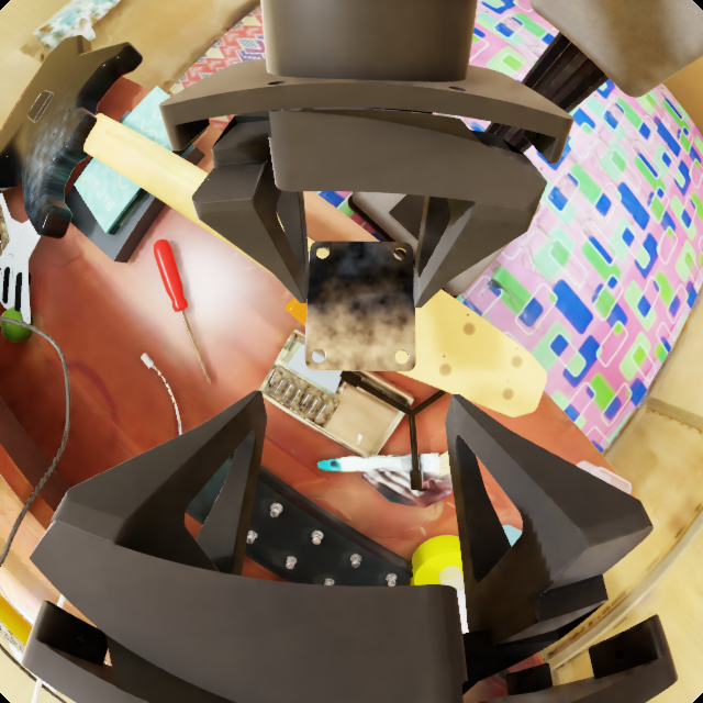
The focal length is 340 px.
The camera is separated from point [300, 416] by 381 mm.
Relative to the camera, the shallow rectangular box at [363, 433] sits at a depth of 384 mm.
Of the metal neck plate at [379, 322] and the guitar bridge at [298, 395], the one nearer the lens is the metal neck plate.
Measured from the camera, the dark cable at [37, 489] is 140 mm away.
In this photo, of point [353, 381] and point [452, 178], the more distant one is point [353, 381].
